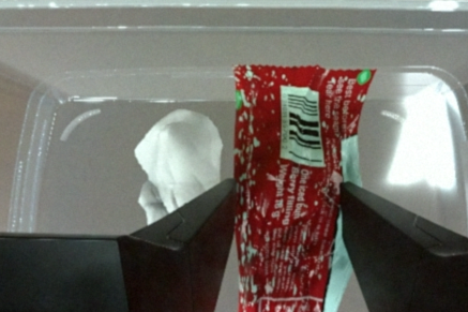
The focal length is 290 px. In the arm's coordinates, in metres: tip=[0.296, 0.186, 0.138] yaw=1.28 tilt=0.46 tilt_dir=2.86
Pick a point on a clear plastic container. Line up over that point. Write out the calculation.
Clear plastic container: pixel (57, 169)
Where the gripper would land: (275, 188)
Gap right in the picture ≈ -0.159 m
Gap up in the picture ≈ 0.010 m
Picture right, in the arm's axes = (cos(yaw), sin(yaw)) = (cos(1.28), sin(1.28)) = (0.287, 0.958)
Picture up, in the arm's axes = (-sin(yaw), cos(yaw)) = (-0.958, 0.287)
Move = gap right × picture right + gap up × picture up = -0.159 × (0.287, 0.958) + 0.010 × (-0.958, 0.287) = (-0.055, -0.149) m
Goal = tip + move = (0.296, 0.186) + (-0.055, -0.149) = (0.241, 0.037) m
Distance to move = √((-0.055)² + (-0.149)²) = 0.159 m
Already lined up (within 0.02 m)? 0.159 ≥ 0.02, so no
